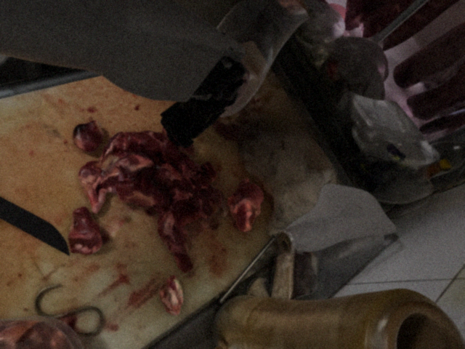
1. How wide is the white packaging seen at [405, 144] from the gripper's point of view? Use millimetres. Reply in plain English.
Probably around 175 millimetres.
2. Okay, the white packaging seen at [405, 144] versus the thin metal rod seen at [272, 241]: which one's closer to the camera? Reply in plain English.
the thin metal rod
3. Tell me the actual length of the white packaging seen at [405, 144]. Use millimetres. Reply in plain English.
Best guess, 283 millimetres.
4. Report the depth value at the long knife seen at [25, 221]. Use millimetres. Reply in plain English.
Looks like 511 millimetres.
5. how far is the long knife seen at [25, 221] from the thin metal rod seen at [272, 241] in real life
Use millimetres. Reply in plain English.
Roughly 438 millimetres.
